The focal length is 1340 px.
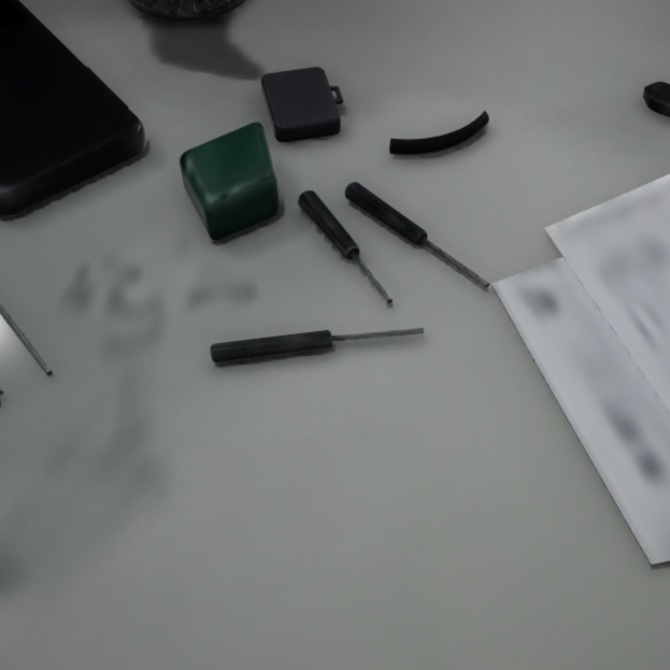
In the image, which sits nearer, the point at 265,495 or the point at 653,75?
the point at 265,495

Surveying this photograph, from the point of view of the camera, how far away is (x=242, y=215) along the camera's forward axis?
0.55 metres

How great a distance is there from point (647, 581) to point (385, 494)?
9.1 centimetres

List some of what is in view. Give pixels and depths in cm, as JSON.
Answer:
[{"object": "black curved strip", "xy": [454, 140], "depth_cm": 58.4}, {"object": "dark green box", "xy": [218, 177], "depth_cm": 54.5}, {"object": "spoked wheel", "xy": [140, 4], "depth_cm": 67.3}, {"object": "small black screwdriver", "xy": [359, 196], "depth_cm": 55.6}, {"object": "dark grey case", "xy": [302, 108], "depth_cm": 59.8}]

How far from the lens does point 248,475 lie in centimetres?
46.3

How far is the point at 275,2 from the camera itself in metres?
0.68

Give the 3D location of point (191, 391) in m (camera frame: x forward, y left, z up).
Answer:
(0.492, 0.053, -0.021)

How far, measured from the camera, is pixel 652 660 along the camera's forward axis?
0.41 metres

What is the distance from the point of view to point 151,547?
17.43 inches

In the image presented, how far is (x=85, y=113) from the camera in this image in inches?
23.28

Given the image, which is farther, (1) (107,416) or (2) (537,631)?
(1) (107,416)

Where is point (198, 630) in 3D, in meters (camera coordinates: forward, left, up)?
(0.420, 0.043, -0.093)

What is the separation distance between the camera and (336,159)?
0.59 meters

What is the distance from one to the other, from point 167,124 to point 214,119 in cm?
2.2

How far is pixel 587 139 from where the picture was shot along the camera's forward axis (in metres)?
0.59

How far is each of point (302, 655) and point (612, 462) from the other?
0.13m

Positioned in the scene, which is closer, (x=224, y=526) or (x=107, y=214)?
(x=224, y=526)

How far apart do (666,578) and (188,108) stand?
314 mm
